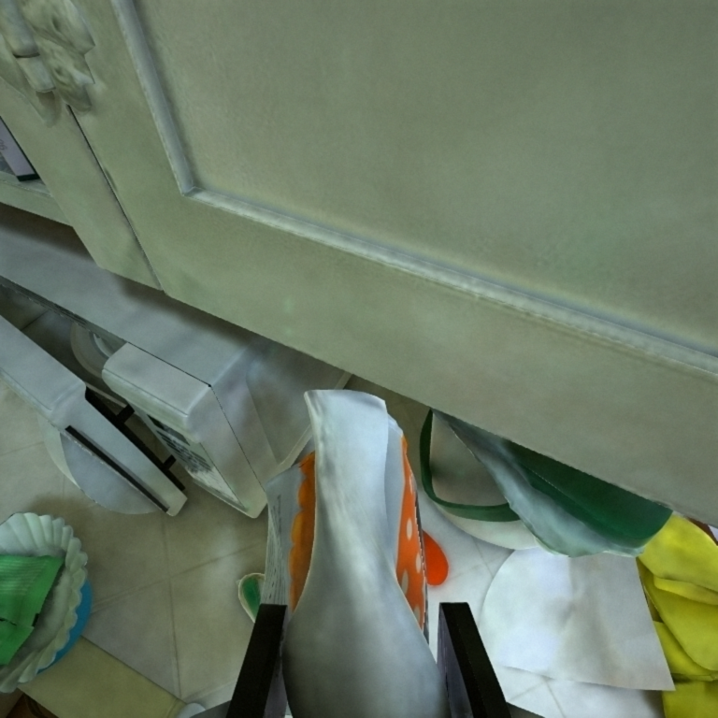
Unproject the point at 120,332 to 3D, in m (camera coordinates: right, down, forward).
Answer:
(-0.176, -0.020, 0.304)

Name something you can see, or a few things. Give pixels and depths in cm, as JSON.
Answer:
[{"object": "crumpled bag", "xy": [376, 629], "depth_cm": 8.4}]

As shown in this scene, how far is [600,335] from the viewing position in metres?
0.115

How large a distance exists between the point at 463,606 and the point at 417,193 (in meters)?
0.109

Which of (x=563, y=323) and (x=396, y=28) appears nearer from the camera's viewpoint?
(x=396, y=28)

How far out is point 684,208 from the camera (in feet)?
0.292

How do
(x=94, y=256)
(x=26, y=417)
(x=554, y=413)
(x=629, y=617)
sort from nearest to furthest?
1. (x=554, y=413)
2. (x=94, y=256)
3. (x=629, y=617)
4. (x=26, y=417)

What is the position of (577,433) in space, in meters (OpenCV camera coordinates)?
(0.078, 0.027, 0.149)

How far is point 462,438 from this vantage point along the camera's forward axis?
29.6 cm

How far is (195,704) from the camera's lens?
0.377m

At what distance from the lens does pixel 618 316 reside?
0.377 ft

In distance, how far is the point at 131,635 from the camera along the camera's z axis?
412mm

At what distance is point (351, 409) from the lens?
12.2cm

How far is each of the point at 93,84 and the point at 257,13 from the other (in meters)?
0.069

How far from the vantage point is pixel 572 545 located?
10.60 inches

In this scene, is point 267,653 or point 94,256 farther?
point 94,256

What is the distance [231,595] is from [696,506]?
42.9cm

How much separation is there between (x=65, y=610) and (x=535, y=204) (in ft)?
1.665
